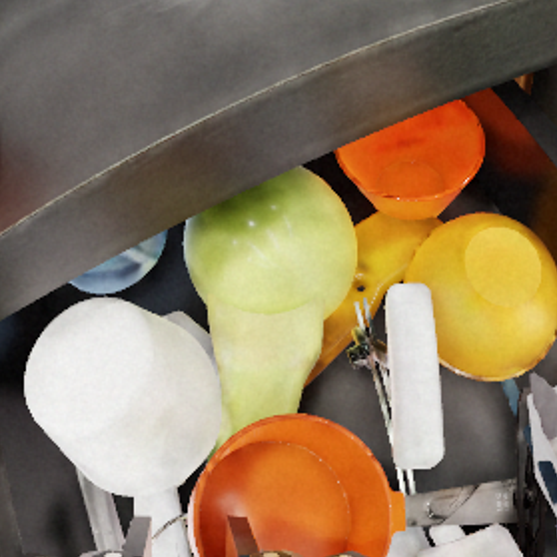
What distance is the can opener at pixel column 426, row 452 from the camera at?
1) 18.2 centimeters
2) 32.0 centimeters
1
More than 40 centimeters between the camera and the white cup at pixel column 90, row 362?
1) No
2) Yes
1
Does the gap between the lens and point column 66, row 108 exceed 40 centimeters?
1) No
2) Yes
1
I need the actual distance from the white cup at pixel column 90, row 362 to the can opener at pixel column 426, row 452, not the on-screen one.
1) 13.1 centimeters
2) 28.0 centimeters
1
